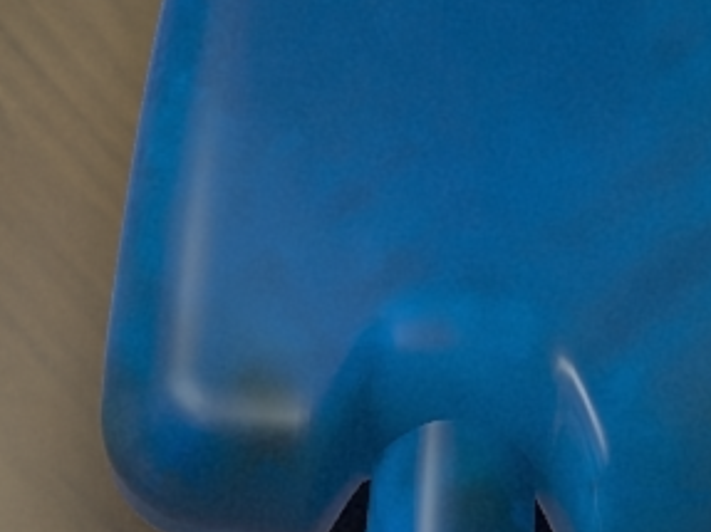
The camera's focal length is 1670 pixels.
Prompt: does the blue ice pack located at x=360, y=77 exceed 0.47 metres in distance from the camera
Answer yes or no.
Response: No.

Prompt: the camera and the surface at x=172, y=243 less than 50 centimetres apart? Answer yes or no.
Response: Yes.

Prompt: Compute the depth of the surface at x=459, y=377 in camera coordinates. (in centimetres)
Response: About 19.6 centimetres.

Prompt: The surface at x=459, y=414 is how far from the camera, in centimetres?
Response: About 19.6 centimetres.

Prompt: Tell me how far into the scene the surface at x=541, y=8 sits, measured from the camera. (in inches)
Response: About 8.8 inches.

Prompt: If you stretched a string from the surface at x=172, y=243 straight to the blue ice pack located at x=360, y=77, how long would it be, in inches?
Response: About 1.3 inches.

